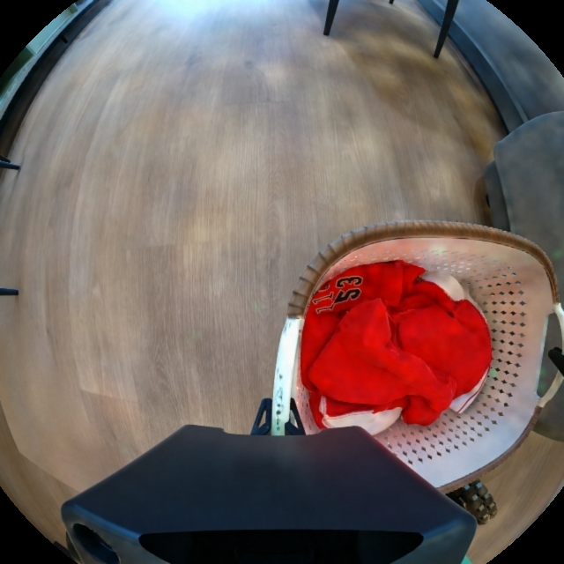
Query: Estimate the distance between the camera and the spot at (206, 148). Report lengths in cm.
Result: 40.3
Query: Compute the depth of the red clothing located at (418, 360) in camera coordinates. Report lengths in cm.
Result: 19.5
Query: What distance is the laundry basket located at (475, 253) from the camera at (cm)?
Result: 17.3
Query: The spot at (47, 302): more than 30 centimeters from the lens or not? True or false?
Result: True
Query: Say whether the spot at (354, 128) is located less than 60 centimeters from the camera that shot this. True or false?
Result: True
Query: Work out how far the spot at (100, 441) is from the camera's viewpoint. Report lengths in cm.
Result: 37.4
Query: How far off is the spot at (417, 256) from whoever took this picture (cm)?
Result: 20.4
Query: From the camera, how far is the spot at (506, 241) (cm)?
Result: 13.1
